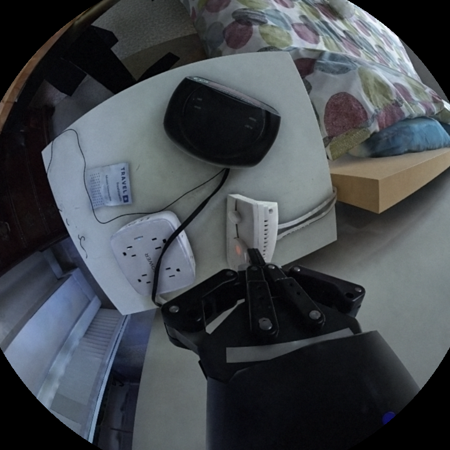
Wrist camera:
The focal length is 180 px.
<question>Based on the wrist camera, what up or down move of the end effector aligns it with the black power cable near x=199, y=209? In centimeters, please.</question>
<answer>up 4 cm</answer>
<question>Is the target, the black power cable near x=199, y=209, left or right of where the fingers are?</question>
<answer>left</answer>
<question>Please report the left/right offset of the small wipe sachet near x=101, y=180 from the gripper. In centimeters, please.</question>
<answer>left 20 cm</answer>
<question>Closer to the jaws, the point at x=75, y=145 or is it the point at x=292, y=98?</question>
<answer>the point at x=292, y=98</answer>
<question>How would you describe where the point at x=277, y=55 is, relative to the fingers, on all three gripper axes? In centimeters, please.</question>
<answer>right 6 cm, up 29 cm, forward 9 cm</answer>
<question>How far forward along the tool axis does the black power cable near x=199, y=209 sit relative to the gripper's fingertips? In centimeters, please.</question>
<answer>5 cm</answer>
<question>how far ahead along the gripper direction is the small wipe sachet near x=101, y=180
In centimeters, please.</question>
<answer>7 cm</answer>
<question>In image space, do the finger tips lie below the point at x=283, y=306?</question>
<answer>no</answer>
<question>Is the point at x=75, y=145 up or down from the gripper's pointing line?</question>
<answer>up</answer>
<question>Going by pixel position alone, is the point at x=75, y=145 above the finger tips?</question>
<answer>yes</answer>
